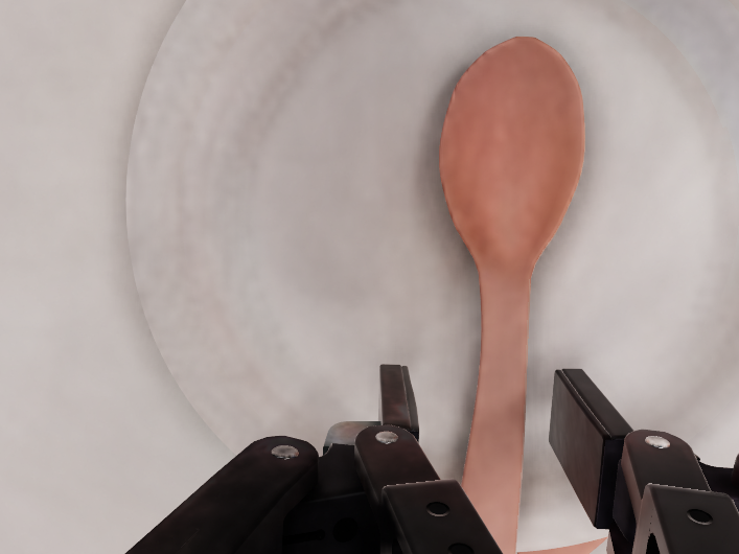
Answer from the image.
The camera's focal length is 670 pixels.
### How far apart are point <384, 8> and the utensil @ <511, 182> in real space, point to point? (in m)
0.05

### Give the depth of the utensil @ <511, 182> relative to the camera. (in m)
0.17

### Taking 0.3 m as the threshold, is point <434, 137> beyond it from the camera? Answer yes or no.
no

